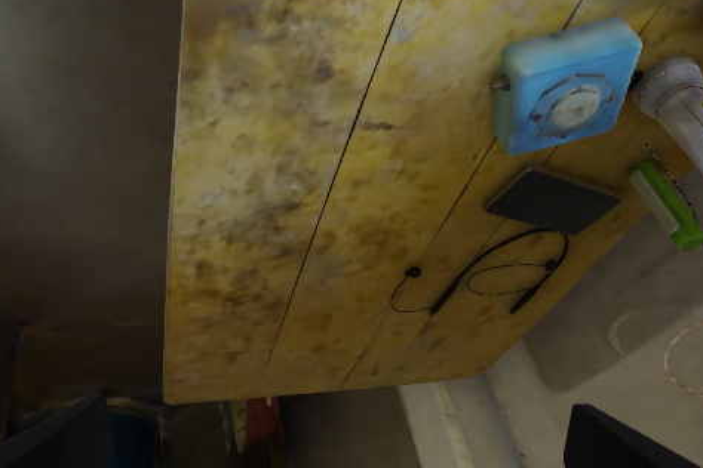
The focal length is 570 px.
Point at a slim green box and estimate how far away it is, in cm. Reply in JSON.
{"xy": [656, 190], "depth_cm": 60.7}
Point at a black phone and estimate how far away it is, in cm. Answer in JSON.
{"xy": [542, 191], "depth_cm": 62.4}
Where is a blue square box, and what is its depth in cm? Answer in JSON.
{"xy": [546, 80], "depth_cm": 45.8}
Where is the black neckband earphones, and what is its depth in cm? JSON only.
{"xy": [441, 299], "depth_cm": 78.3}
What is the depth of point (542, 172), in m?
0.597
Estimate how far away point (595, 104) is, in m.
0.479
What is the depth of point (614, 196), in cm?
66.0
